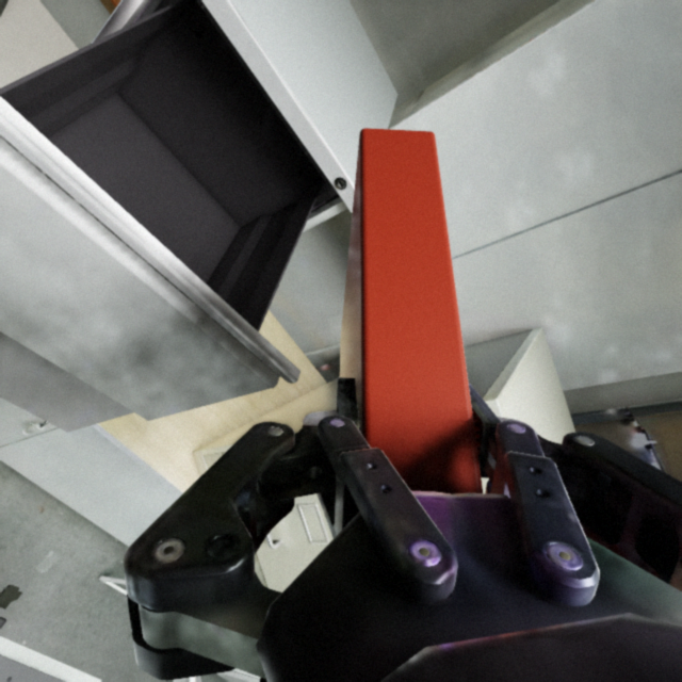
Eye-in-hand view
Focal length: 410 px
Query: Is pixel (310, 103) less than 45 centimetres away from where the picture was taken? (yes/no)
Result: no
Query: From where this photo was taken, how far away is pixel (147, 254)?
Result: about 33.9 centimetres
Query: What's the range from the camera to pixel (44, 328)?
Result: about 46.3 centimetres
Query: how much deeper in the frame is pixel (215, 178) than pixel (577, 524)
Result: about 69.4 centimetres
